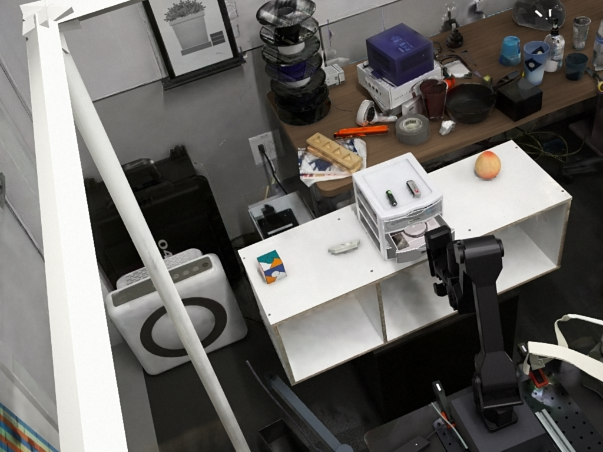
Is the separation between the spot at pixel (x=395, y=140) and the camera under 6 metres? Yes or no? yes
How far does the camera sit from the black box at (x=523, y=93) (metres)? 2.24 metres
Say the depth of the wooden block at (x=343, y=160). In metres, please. 2.20 metres
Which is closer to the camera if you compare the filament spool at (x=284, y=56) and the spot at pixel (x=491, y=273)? the spot at pixel (x=491, y=273)
